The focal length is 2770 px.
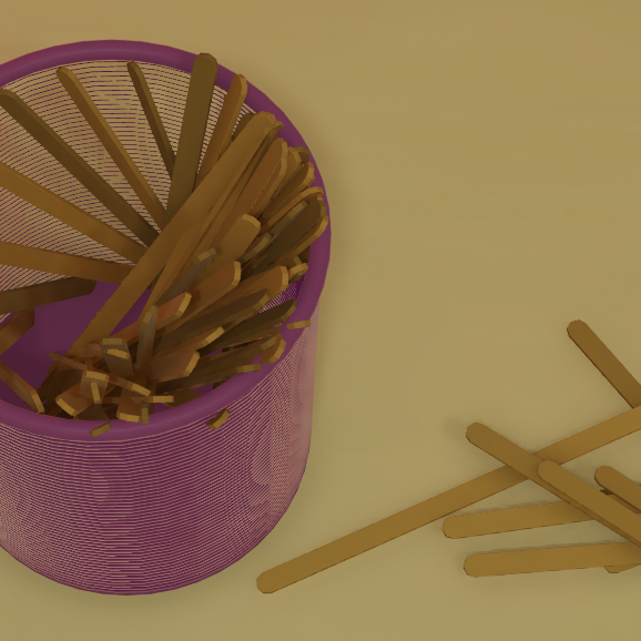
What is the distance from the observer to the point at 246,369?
1.742ft

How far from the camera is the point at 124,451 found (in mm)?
540

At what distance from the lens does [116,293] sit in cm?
60.1

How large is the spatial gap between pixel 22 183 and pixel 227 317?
6.1 cm

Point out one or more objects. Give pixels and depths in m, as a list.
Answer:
- loose tan wooden stick (336, 551): 0.618 m
- wooden sticks (206, 297): 0.549 m
- wooden stirrer (22, 112): 0.568 m

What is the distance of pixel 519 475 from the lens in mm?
625

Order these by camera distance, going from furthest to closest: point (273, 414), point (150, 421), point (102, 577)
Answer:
1. point (102, 577)
2. point (273, 414)
3. point (150, 421)

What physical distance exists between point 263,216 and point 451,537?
0.097 metres

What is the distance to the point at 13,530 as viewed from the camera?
23.57 inches

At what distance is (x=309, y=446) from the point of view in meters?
0.631

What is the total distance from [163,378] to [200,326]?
0.014 meters

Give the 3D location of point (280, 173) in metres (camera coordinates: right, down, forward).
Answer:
(-0.008, -0.029, 0.550)

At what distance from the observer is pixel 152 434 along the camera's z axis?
53.0 cm

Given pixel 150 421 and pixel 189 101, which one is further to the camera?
pixel 189 101

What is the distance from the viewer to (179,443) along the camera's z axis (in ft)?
1.781

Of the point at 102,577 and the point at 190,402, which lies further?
the point at 102,577

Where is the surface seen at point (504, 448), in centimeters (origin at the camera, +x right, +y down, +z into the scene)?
(4.1, 2.9, 62.0)

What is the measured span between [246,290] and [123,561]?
80mm
